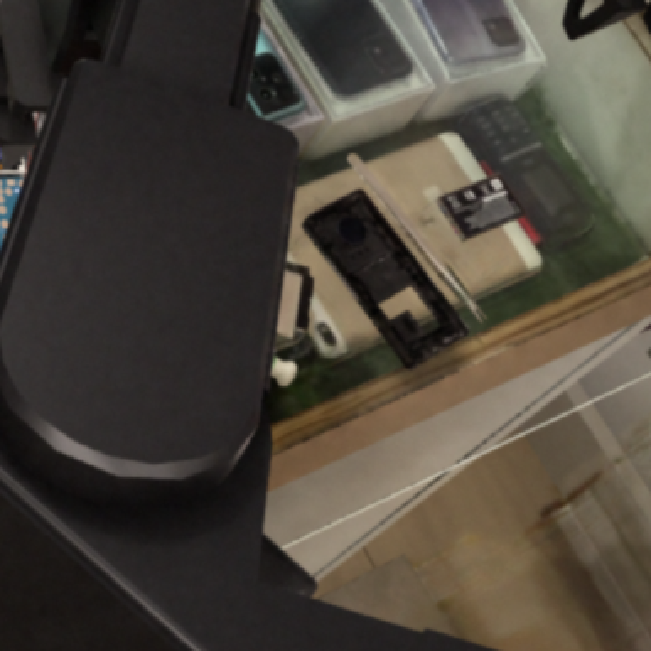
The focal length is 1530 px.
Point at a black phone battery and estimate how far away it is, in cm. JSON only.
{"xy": [462, 204], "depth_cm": 97.2}
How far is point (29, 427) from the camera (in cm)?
39.7
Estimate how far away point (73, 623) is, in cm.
41.2
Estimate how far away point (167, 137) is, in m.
0.49
